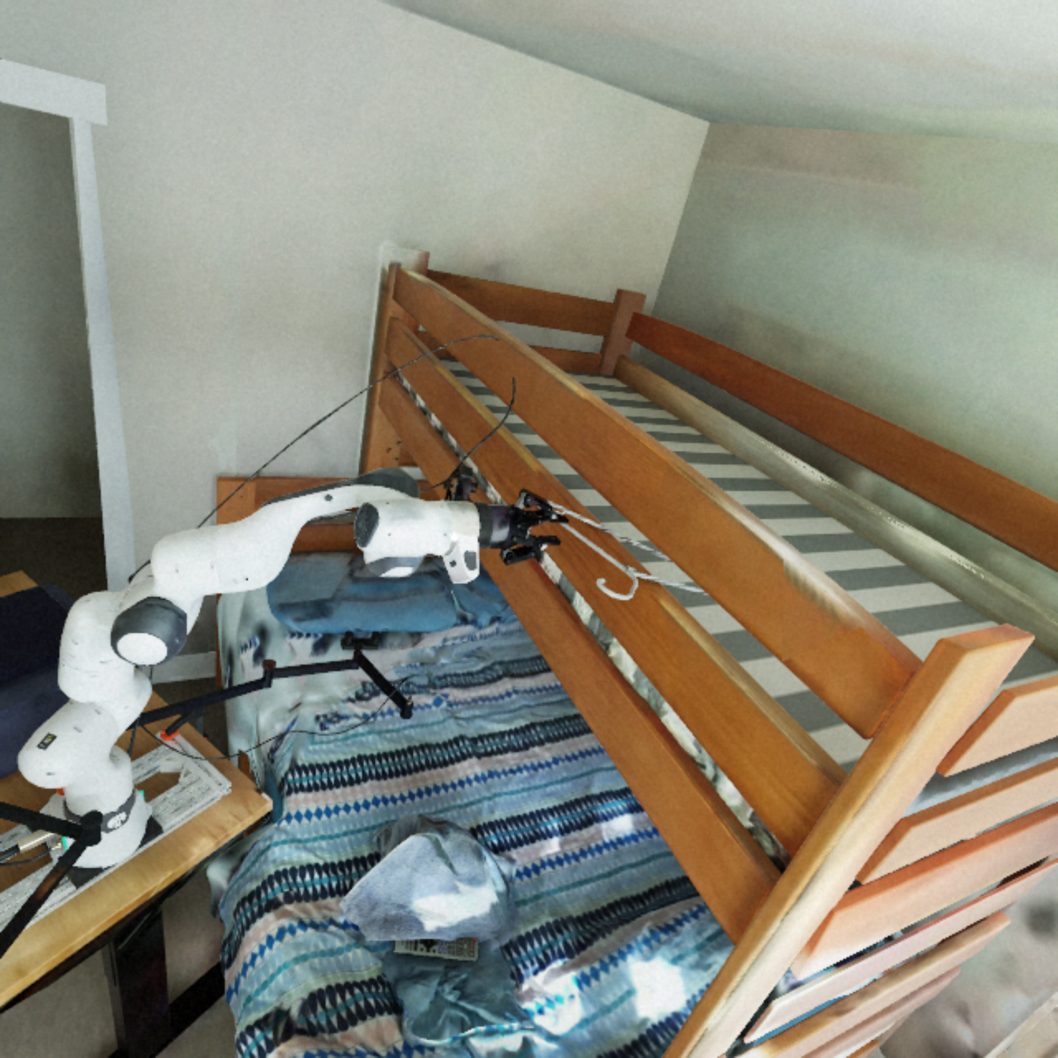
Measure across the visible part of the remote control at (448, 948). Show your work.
True span ≈ 19.1 cm
Endpoints: (393, 948), (478, 948)
Span in pixels = 478 − 393 = 85 px
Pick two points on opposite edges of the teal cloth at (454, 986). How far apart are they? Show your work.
True span ≈ 25.5 cm
Endpoints: (401, 999), (514, 973)
Span in pixels = √((514 − 401)² + (999 − 973)²) = 116 px
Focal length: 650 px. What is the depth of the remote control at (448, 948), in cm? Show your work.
Distance from the camera = focal length × true span / span in pixels = 650 × 19.1 / 85 = 146.1 cm
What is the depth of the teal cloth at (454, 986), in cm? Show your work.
Distance from the camera = focal length × true span / span in pixels = 650 × 25.5 / 116 = 142.9 cm
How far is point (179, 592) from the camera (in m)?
1.008
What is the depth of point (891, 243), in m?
1.898
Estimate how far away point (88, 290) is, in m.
1.958
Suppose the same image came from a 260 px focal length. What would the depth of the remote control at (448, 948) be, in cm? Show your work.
Distance from the camera = focal length × true span / span in pixels = 260 × 19.1 / 85 = 58.4 cm
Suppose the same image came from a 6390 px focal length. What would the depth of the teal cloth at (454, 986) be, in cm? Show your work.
Distance from the camera = focal length × true span / span in pixels = 6390 × 25.5 / 116 = 1404.7 cm
